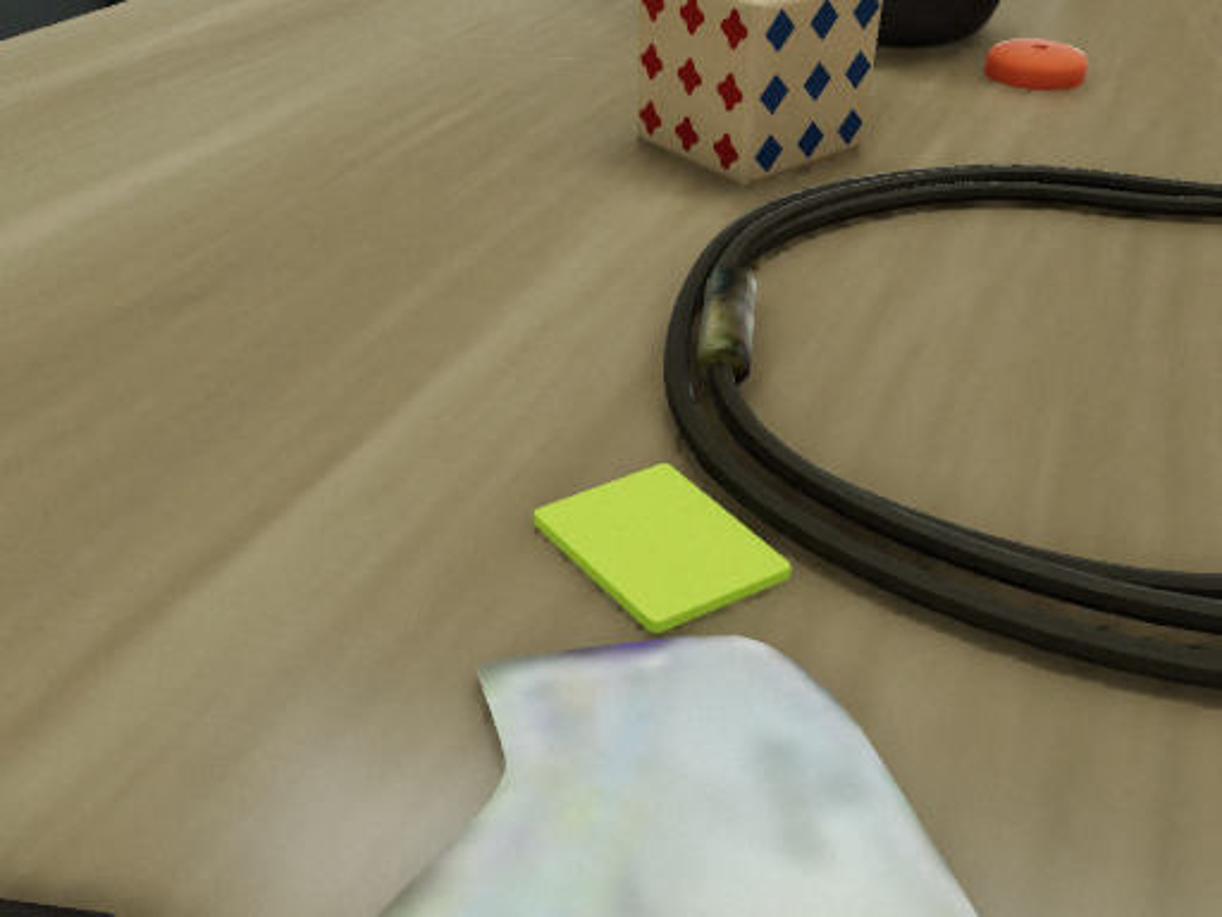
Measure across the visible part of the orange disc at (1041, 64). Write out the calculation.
Physical span: about 3.7 cm
Endpoints: (986, 64), (1087, 64)
Apparent span = 1087 - 986 = 101 px
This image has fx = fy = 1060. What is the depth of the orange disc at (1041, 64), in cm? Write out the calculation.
Distance from the camera = focal length * physical span / apparent span = 1060 * 3.7 / 101 = 38.8 cm
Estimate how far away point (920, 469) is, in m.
0.22
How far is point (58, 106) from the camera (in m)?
0.40
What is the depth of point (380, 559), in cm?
20.3
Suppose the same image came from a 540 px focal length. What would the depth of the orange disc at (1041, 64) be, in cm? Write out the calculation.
Distance from the camera = focal length * physical span / apparent span = 540 * 3.7 / 101 = 19.8 cm
